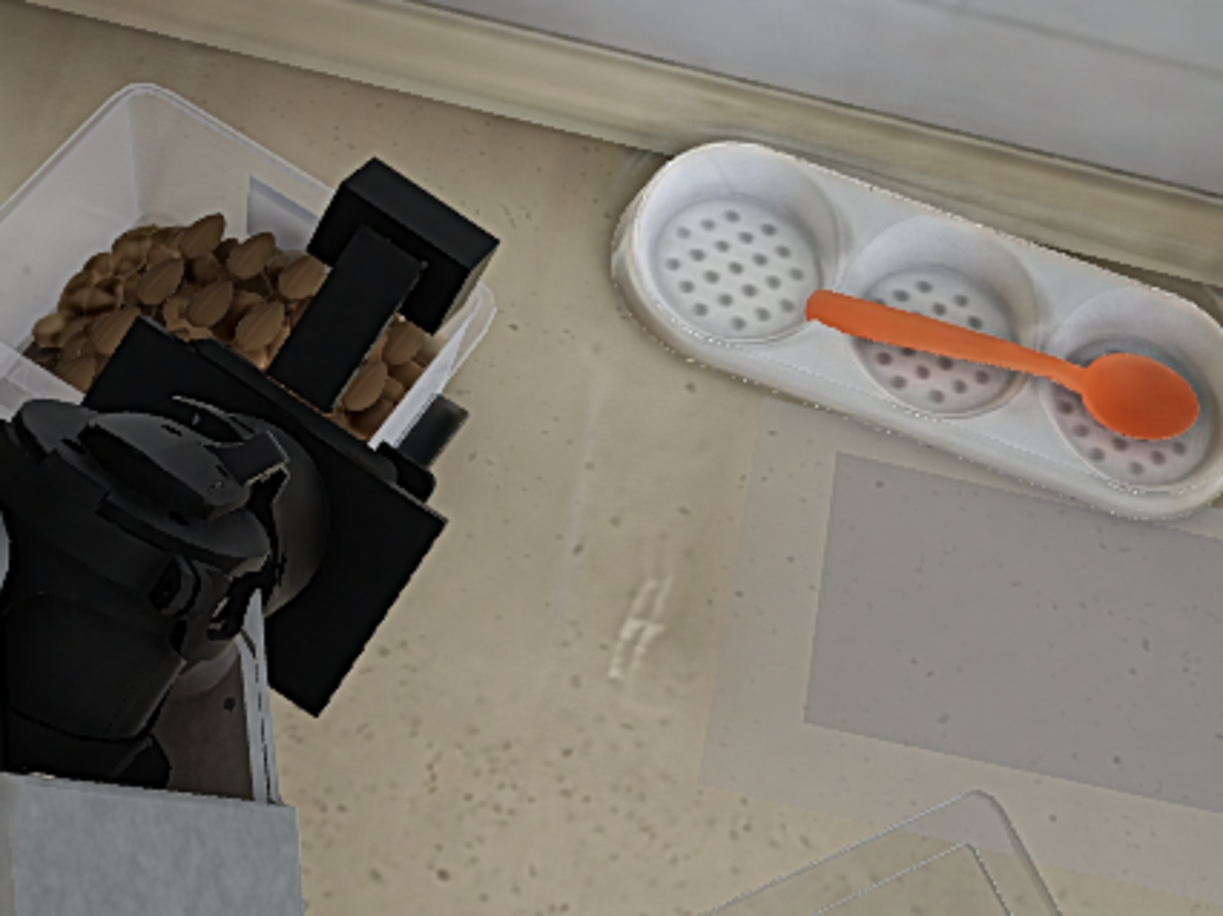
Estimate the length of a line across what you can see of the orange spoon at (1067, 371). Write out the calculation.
True span: about 14.6 cm
Edge pixels: (875, 301), (1196, 418)
Span in pixels = sqrt((1196 - 875)^2 + (418 - 301)^2) = 342 px
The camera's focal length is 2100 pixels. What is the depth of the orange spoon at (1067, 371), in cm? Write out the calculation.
Depth = focal length * true span / span in pixels = 2100 * 14.6 / 342 = 89.6 cm
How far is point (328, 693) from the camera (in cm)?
57.6
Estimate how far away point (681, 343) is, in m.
0.873
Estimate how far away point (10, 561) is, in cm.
42.7
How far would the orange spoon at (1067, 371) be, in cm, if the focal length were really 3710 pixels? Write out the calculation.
Depth = focal length * true span / span in pixels = 3710 * 14.6 / 342 = 158.4 cm
